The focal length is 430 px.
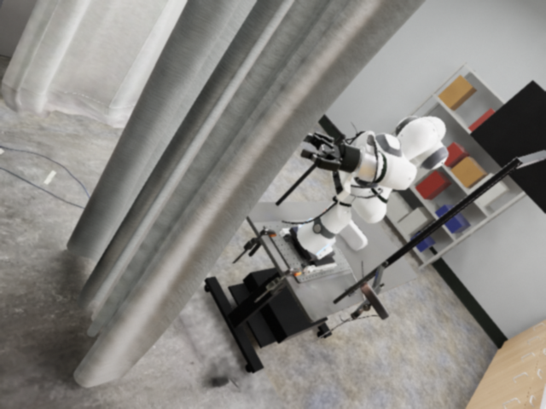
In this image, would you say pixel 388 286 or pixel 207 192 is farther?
pixel 388 286

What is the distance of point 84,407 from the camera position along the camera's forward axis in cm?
168.7

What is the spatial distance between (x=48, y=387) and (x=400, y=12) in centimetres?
177.2

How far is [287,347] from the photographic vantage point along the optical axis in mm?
2643

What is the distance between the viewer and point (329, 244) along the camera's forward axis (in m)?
1.889

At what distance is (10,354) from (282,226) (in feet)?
3.982

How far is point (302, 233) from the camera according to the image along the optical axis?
188.4 cm

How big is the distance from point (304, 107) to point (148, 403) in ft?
4.882

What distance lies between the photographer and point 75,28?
2.442 meters

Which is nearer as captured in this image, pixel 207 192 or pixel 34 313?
pixel 207 192

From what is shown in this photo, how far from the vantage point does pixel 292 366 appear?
2555 mm

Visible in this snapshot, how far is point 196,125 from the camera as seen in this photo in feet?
4.484

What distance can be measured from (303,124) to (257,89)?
0.539 ft

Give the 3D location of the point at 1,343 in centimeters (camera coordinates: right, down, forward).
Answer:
(-105.3, 54.1, 165.1)

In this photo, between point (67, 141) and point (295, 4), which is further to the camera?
point (67, 141)

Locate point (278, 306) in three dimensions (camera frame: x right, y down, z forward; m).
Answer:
(0.033, 0.608, 2.542)

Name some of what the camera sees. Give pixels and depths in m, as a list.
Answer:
- grey curtain [310,64]: 0.997 m

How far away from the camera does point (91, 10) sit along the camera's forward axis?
2484mm
